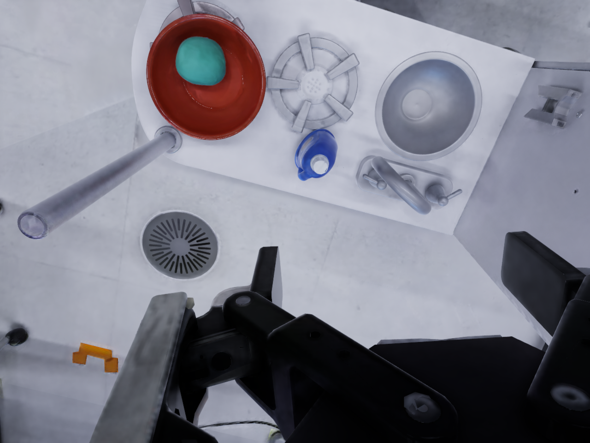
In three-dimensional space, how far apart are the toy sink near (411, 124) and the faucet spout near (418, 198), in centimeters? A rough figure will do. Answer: 23 centimeters.
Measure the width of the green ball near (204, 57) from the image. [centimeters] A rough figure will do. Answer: 7 centimeters.
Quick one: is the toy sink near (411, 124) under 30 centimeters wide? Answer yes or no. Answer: Yes.
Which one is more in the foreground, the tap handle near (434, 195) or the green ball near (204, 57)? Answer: The green ball.
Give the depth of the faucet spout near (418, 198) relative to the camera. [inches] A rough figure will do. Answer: 20 inches.
